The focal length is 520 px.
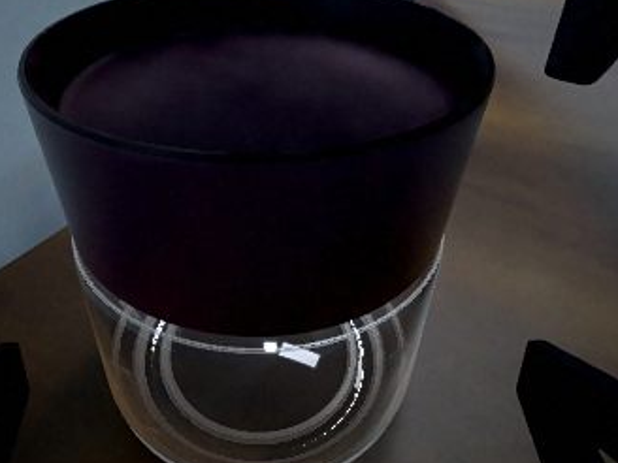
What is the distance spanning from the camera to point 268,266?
8.3cm

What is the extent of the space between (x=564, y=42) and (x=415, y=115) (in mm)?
33

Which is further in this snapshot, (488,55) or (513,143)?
(513,143)

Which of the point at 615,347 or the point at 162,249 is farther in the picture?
the point at 615,347

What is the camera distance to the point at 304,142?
95 millimetres

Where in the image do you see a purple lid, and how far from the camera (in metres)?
(208, 192), 0.072 metres

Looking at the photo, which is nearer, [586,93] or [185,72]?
[185,72]

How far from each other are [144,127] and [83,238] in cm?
2.4

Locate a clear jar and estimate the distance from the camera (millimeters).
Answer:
[225,407], 108 millimeters

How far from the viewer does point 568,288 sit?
0.199m

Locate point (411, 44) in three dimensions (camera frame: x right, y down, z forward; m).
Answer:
(0.025, -0.047, 0.126)

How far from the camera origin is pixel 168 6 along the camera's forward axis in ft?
0.428

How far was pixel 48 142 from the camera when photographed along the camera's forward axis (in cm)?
8.1

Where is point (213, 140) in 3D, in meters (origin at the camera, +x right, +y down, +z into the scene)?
(-0.018, -0.017, 0.094)

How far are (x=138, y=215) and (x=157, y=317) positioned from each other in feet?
0.083

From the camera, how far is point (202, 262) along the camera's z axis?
3.24 inches

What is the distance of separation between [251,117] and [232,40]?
1.77 inches

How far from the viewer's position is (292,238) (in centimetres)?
7.9

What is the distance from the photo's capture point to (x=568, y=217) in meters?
0.231
